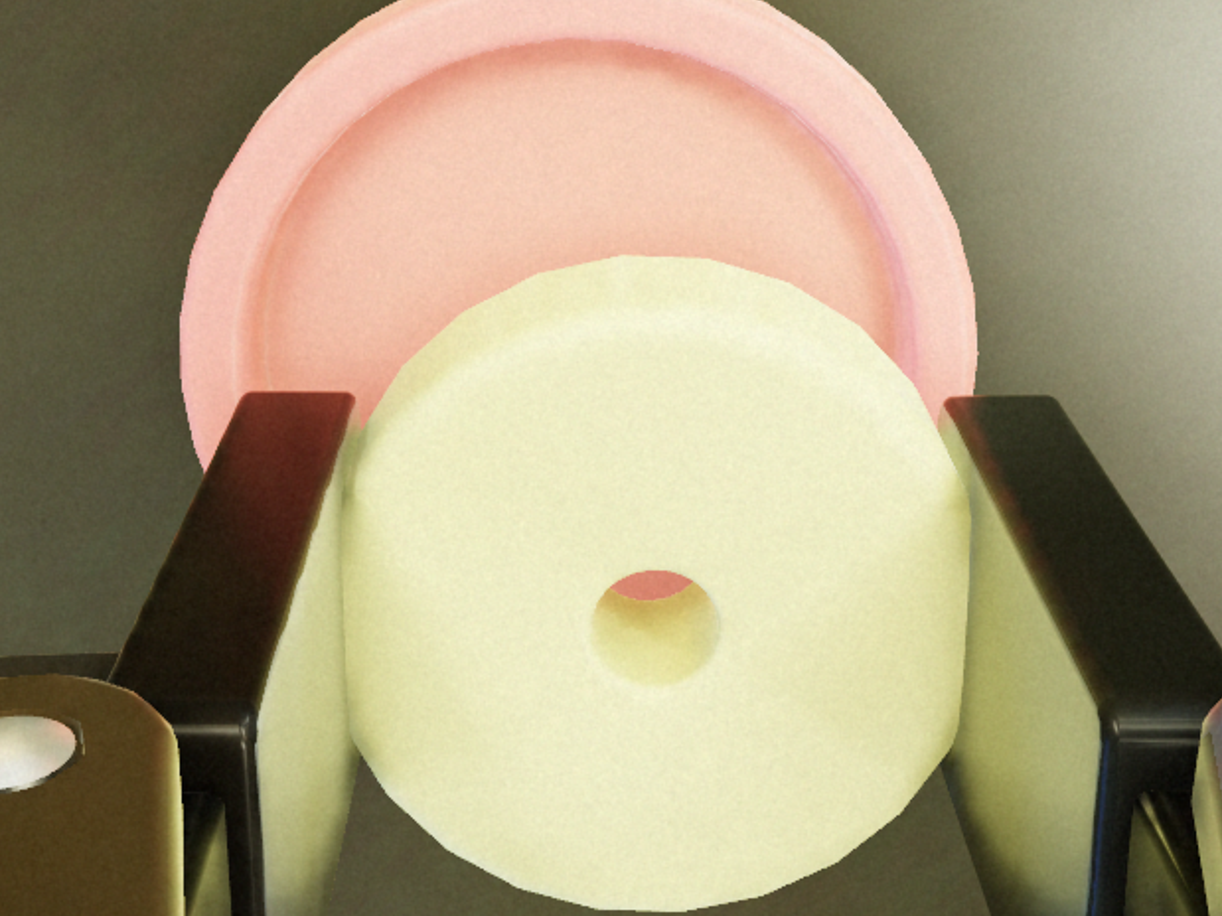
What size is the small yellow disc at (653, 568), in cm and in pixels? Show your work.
Physical size ≈ 3.7 cm
Endpoints: (643, 910), (664, 256)
Size in pixels = sqrt((664 - 643)^2 + (910 - 256)^2) = 654 px
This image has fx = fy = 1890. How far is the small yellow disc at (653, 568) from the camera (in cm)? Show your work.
Distance = focal length * physical size / size in pixels = 1890 * 3.7 / 654 = 10.7 cm
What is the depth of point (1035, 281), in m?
0.189
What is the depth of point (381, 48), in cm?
12.1
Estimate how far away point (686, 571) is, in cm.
10.2
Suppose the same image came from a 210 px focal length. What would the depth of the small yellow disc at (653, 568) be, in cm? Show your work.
Distance = focal length * physical size / size in pixels = 210 * 3.7 / 654 = 1.2 cm
